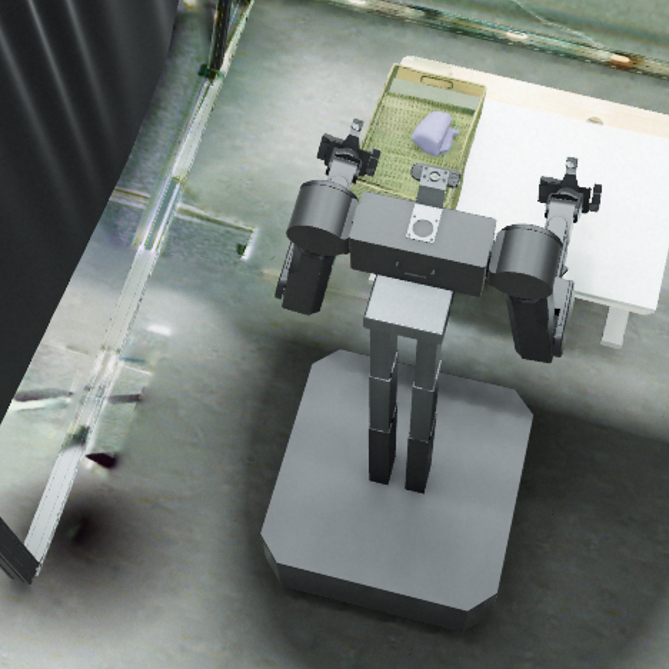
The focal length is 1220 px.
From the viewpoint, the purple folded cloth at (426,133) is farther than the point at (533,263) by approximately eighty-six centimetres.
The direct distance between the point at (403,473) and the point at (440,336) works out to ninety-one centimetres.
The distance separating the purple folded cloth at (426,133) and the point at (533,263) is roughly ninety-five centimetres.
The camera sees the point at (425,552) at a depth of three hundred six centimetres.
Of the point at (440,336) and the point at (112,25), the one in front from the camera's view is the point at (440,336).
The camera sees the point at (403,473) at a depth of three hundred fifteen centimetres.
